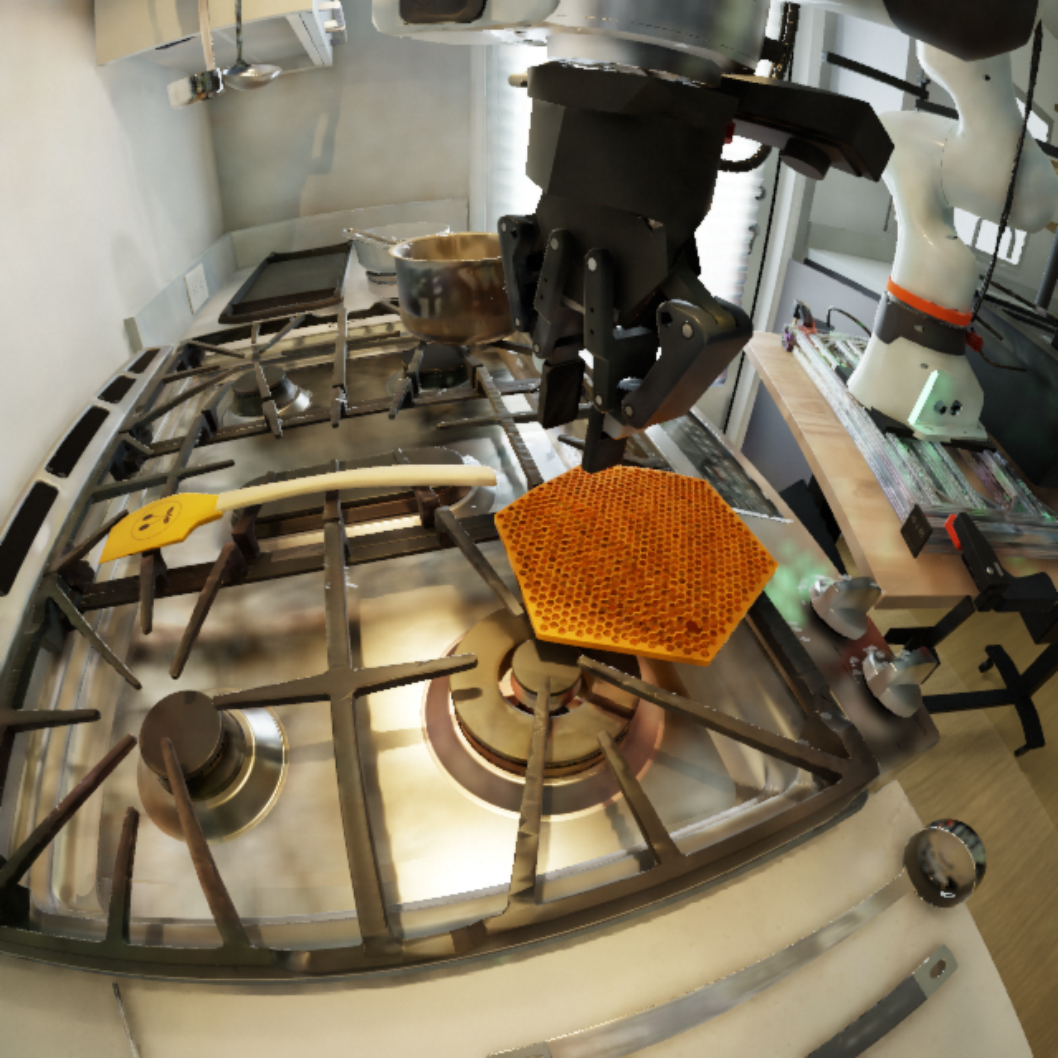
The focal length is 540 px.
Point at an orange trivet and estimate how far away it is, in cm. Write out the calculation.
Location: (645, 551)
Opposite edges: (501, 539), (768, 582)
Span in the image = sqrt((768 - 501)**2 + (582 - 539)**2) = 270 px
Actual span ~ 17.4 cm
Depth = focal length * actual span / span in the image = 540 * 17.4 / 270 = 34.8 cm
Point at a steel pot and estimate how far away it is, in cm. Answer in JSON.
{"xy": [450, 270], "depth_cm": 51.0}
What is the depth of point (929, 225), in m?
0.418
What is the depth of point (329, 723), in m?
0.323
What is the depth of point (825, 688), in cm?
26.4
